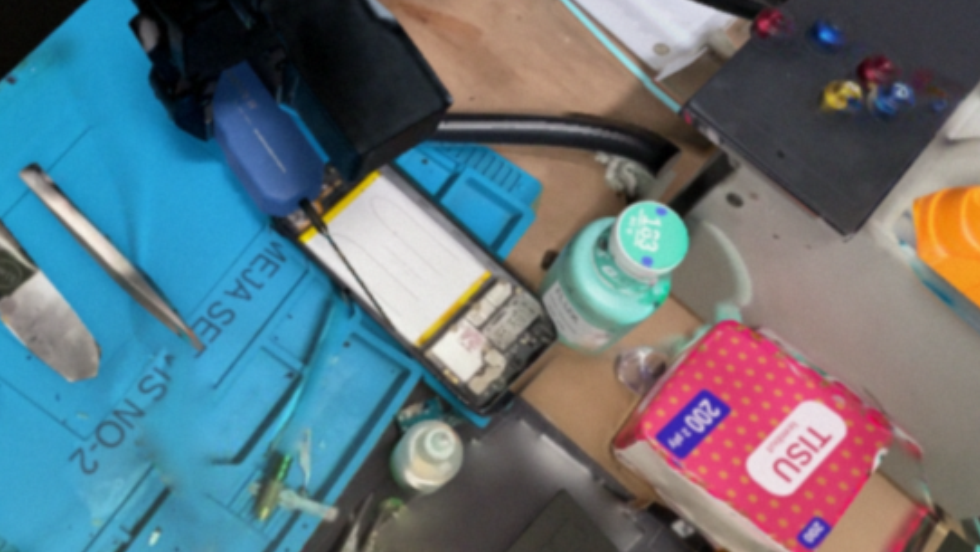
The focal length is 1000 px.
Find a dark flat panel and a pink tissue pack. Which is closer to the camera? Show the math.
Dark flat panel: at (857, 129), depth ≈ 45.5 cm
Pink tissue pack: at (698, 424), depth ≈ 52.7 cm
Compare the depths: 45.5 < 52.7
Closer to the camera: dark flat panel
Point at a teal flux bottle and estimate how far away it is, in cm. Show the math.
Position in the image: (592, 290)
Endpoints: (559, 254), (633, 329)
Size in pixels = sqrt((633 - 559)^2 + (329 - 254)^2) = 105 px
True size ≈ 5.6 cm
Distance = focal length * true size / size in pixels = 1000 * 5.6 / 105 = 53.3 cm
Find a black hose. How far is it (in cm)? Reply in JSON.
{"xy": [601, 138], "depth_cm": 59.6}
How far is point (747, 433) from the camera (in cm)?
52.9
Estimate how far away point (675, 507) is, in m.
0.554
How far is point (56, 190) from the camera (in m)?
0.571
